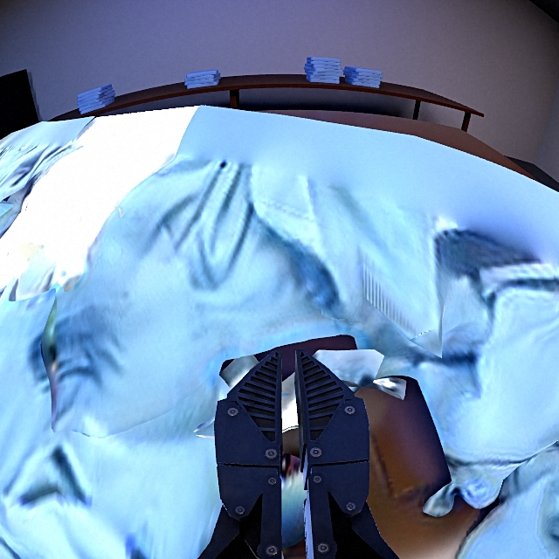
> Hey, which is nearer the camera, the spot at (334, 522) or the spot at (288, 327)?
The spot at (334, 522).
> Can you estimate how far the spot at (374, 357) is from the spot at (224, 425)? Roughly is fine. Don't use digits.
Thirteen centimetres.
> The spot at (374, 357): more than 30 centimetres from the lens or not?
Nope.
